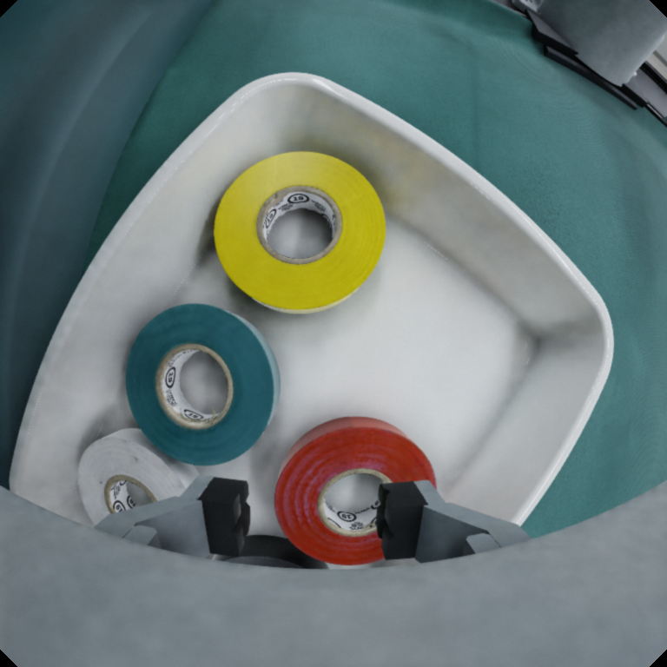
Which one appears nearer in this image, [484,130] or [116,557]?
[116,557]

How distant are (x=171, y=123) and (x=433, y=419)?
0.23 meters

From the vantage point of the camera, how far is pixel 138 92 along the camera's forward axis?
0.14 metres

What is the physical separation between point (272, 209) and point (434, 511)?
13.2 cm

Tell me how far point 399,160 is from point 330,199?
36 mm

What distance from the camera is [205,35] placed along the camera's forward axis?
0.15 metres

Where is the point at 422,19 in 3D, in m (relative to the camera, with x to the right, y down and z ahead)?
(0.074, -0.261, 0.163)

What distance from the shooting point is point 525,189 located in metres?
0.16

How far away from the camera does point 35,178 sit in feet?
0.34

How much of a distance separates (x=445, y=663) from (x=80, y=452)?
200mm

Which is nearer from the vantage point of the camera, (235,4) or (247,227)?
(247,227)

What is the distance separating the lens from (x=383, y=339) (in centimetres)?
14.9

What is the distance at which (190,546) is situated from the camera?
0.06 meters

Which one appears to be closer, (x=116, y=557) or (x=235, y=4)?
(x=116, y=557)

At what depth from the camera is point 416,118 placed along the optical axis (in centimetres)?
15.8

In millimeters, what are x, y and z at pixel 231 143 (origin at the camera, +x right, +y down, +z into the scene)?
(-46, -86, 120)

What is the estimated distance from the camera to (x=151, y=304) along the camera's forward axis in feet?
0.45

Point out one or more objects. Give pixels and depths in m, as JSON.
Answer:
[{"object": "yellow tape", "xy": [252, 227], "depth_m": 0.127}, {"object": "green tape", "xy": [254, 396], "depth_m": 0.125}, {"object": "red tape", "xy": [362, 447], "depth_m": 0.128}]
